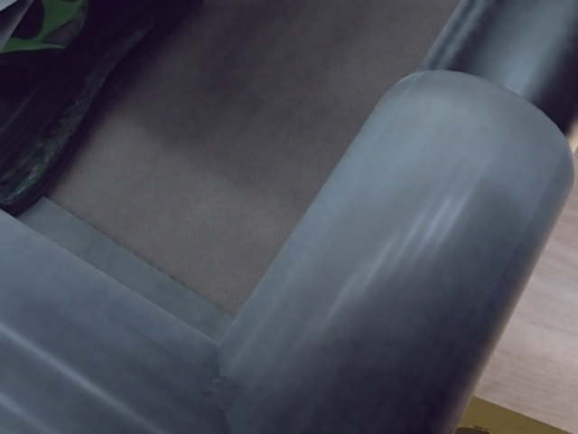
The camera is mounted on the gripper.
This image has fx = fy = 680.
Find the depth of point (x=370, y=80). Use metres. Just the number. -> 0.254
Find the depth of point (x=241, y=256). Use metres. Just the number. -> 0.229
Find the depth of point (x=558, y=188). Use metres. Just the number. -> 0.033
